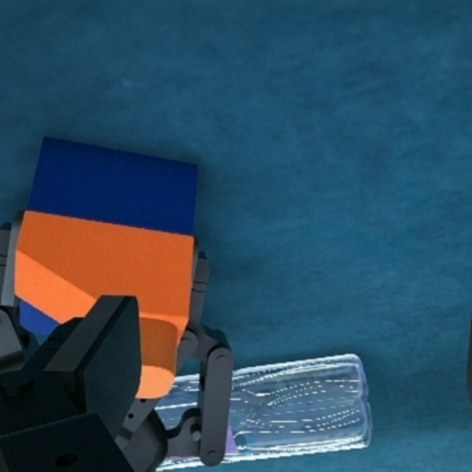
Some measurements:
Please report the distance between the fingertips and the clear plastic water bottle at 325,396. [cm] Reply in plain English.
Straight-line range from the fingertips to the clear plastic water bottle at 325,396: 28.1 cm.
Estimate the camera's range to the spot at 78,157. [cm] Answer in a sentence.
The spot at 78,157 is at a depth of 28.8 cm.
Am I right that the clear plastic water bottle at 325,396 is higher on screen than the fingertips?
No.
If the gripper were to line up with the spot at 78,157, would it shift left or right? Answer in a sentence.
Aligning the TCP with the spot at 78,157 requires a shift to the left.
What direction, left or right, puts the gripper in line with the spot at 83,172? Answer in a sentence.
The spot at 83,172 is positioned to the gripper's left.
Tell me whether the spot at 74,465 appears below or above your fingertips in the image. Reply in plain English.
In the image, the spot at 74,465 is below the fingertips.
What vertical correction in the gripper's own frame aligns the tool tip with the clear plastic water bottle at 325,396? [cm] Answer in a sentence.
The up/down move of the end effector in its own frame that lines it up with the clear plastic water bottle at 325,396 is 14.9 cm down.
